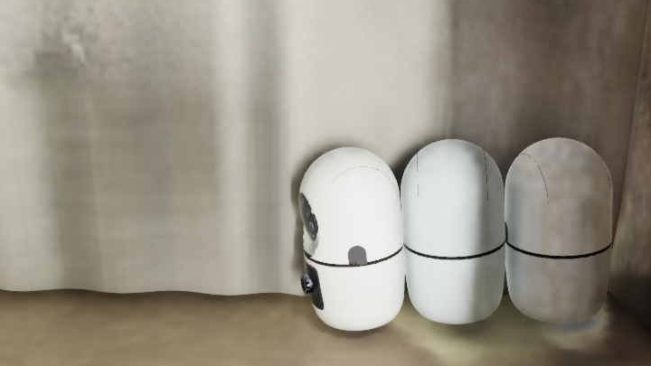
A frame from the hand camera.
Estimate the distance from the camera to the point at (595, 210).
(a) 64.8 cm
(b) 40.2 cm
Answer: b
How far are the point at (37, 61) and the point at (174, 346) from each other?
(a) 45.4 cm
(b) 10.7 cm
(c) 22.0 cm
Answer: c
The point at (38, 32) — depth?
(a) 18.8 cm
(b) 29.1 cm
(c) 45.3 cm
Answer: c
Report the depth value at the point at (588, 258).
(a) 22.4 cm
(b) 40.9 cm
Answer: b
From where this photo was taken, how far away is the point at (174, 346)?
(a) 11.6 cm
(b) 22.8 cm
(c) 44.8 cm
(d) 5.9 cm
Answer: c
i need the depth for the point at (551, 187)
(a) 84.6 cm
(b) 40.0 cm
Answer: b
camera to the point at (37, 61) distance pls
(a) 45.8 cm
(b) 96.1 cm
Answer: a
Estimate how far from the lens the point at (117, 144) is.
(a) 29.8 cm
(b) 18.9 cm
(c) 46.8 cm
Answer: c
